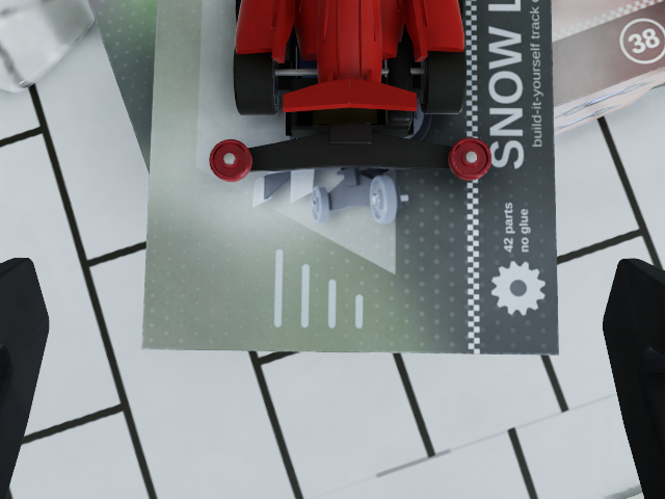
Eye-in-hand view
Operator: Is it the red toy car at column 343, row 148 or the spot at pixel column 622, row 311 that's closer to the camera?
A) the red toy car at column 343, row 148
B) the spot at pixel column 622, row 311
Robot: B
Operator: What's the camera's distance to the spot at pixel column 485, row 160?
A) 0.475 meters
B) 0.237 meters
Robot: B
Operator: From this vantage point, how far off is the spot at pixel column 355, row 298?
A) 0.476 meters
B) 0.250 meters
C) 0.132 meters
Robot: B
